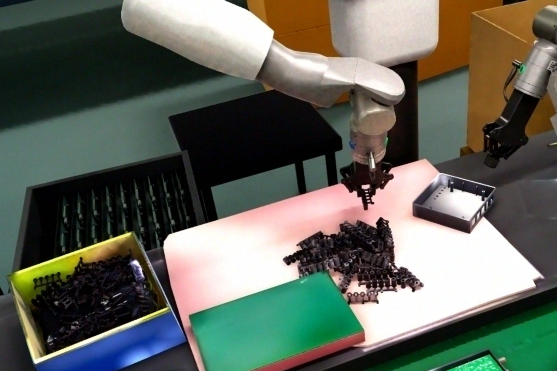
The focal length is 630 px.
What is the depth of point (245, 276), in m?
1.055
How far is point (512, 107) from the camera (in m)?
1.090
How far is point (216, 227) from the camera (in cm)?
117.9
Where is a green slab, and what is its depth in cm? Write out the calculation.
Location: (238, 328)
Edge pixels: (200, 354), (349, 305)
Size in pixels = √((349 - 200)² + (354 - 305)²) = 157 px
Real size ≈ 22.7 cm
Distance = focal length · real size / size in pixels = 630 · 22.7 / 157 = 91.1 cm
